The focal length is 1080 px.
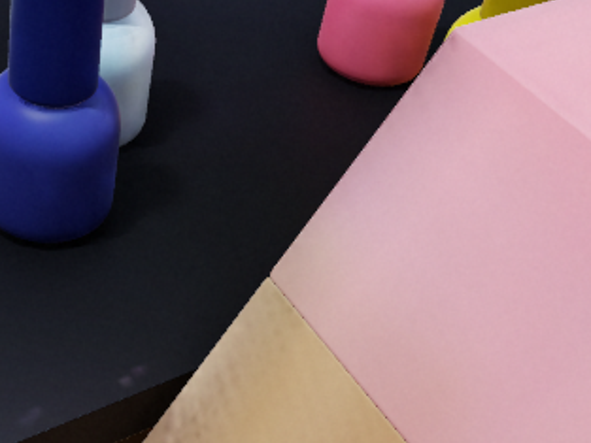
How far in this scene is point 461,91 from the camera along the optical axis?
19.3cm

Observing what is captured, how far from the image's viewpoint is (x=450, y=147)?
193 mm

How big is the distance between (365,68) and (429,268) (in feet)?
0.415

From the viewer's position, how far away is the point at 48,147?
22.3cm

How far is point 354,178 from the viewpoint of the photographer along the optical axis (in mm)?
204

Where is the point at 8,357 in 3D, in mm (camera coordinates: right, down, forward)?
(-59, 28, 219)

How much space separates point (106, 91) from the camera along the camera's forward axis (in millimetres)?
234

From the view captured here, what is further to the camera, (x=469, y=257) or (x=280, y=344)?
(x=280, y=344)

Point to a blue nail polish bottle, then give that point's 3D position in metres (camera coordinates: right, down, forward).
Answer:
(57,193), at (-0.052, -0.006, 0.232)

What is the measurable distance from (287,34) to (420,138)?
13.9cm

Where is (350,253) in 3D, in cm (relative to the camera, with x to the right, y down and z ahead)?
(1.0, 0.6, 20.3)

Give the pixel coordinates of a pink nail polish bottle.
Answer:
[382,27]

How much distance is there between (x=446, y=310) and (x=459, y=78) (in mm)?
40

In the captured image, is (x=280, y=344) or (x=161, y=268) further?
(x=161, y=268)

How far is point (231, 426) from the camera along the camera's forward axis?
21.5 cm

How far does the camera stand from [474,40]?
0.634ft

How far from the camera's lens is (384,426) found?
19.4 cm

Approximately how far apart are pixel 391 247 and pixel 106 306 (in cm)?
7.1
